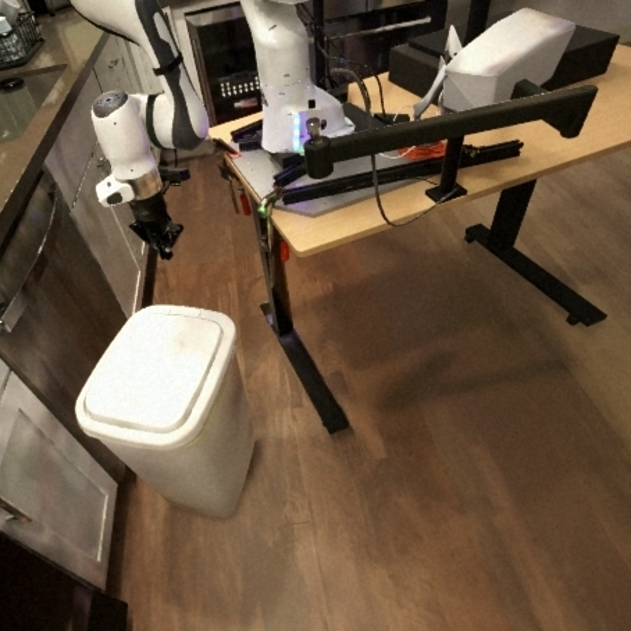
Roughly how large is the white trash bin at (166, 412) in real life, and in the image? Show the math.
Physical size ≈ 49.9 cm
Edges: (149, 486), (194, 307)
Apparent size = √((194 − 149)² + (486 − 307)²) = 185 px
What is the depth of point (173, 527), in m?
1.357
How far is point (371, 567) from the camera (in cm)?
120.3
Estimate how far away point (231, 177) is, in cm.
120.6
